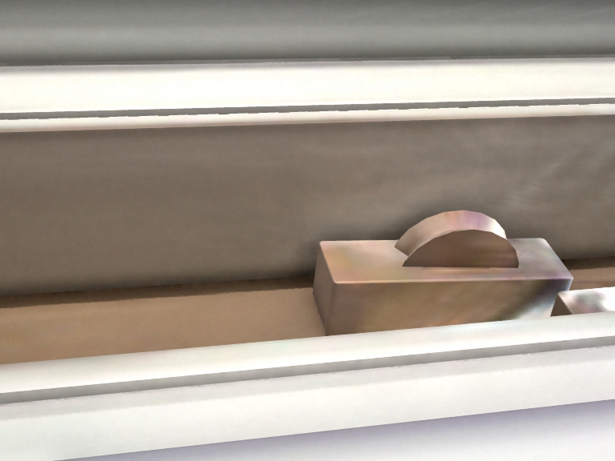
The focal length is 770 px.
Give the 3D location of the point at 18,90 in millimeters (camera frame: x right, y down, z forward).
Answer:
(-51, -25, 134)

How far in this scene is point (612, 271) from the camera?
163 mm

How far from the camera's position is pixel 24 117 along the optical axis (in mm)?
128

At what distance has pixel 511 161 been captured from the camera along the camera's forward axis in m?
0.146

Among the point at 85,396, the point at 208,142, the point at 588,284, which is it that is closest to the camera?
the point at 85,396

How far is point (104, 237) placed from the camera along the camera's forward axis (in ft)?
0.451

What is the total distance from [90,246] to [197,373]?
6.4cm

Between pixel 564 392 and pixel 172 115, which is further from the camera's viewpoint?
pixel 172 115

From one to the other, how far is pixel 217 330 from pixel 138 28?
59 millimetres

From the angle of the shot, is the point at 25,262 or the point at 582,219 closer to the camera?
the point at 25,262

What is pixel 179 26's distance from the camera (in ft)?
0.478

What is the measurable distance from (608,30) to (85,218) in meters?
0.115

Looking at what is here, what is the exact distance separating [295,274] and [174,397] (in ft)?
0.238

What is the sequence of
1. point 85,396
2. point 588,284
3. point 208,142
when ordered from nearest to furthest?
1. point 85,396
2. point 208,142
3. point 588,284

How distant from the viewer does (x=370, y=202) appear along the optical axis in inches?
5.72

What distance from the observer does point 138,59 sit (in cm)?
14.8

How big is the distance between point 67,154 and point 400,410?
0.074 metres

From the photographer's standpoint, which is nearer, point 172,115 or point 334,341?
point 334,341

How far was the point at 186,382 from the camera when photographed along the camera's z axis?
8.2cm

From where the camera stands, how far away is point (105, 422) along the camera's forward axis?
0.249ft

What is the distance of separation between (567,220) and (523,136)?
0.025m

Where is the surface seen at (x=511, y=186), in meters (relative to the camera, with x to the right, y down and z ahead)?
(0.039, -0.009, 0.150)

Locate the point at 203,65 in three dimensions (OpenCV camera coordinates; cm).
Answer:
(-2.0, -3.2, 14.9)
